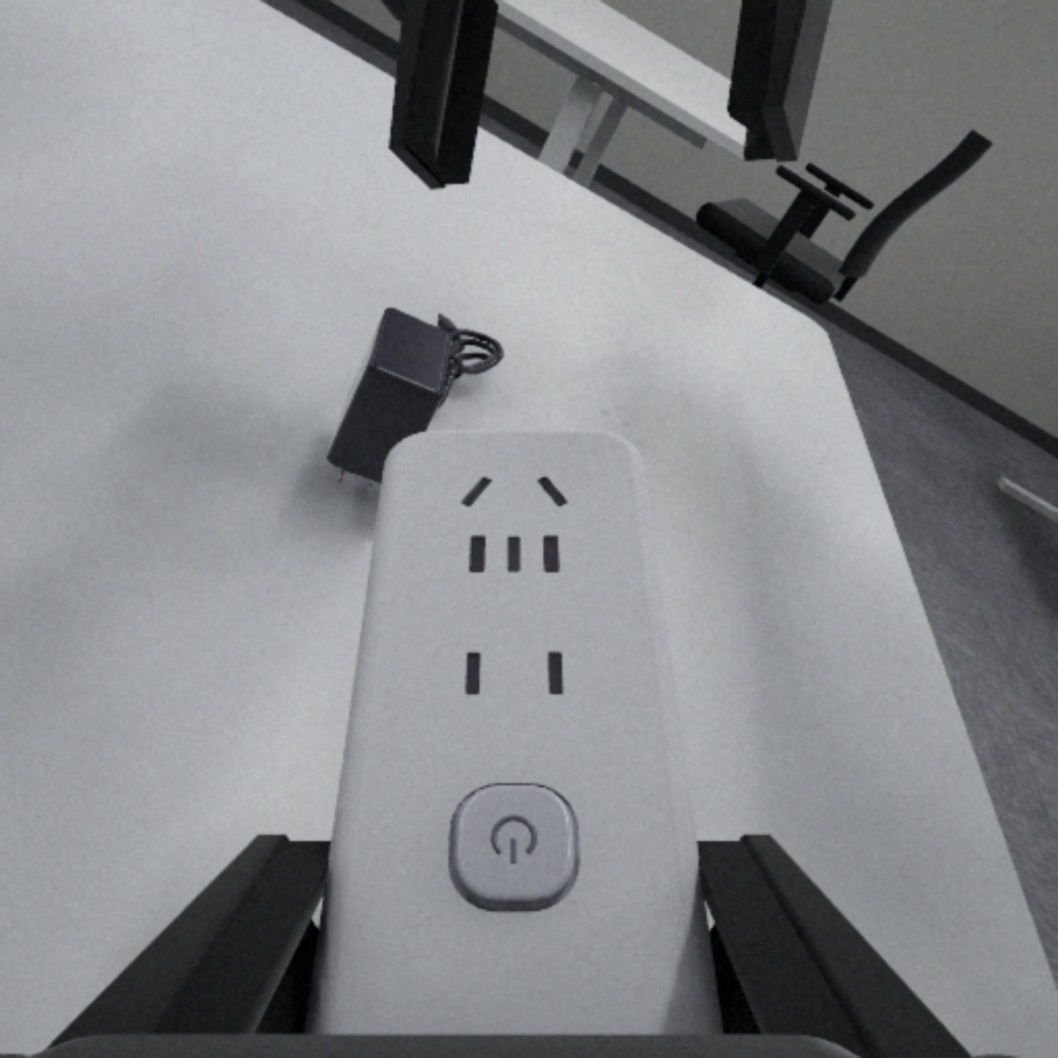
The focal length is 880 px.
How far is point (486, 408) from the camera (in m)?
0.462
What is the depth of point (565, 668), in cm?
13.7
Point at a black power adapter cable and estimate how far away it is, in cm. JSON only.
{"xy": [459, 341], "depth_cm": 47.6}
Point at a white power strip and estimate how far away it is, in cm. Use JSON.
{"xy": [457, 800], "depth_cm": 12.2}
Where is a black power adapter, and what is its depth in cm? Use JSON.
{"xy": [401, 364], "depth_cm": 32.1}
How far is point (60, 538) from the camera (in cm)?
27.2
